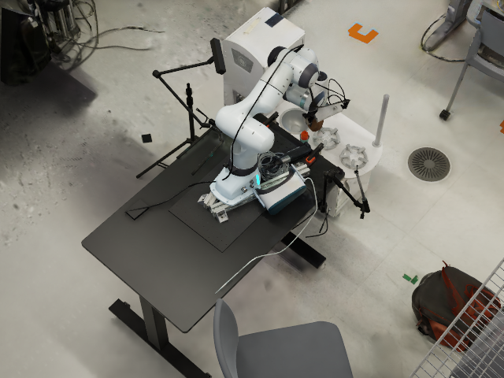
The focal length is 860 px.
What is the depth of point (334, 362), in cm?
351.2
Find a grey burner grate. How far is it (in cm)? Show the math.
Location: (350, 153)
Edges: (340, 155), (367, 159)
Apparent span = √((367 - 340)² + (159 - 155)²) = 27 px
Real span ≈ 13.2 cm
Distance from the camera = focal length × real span / apparent span = 860 × 13.2 / 27 = 420.4 cm
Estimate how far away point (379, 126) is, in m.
4.03
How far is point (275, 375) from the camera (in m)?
3.48
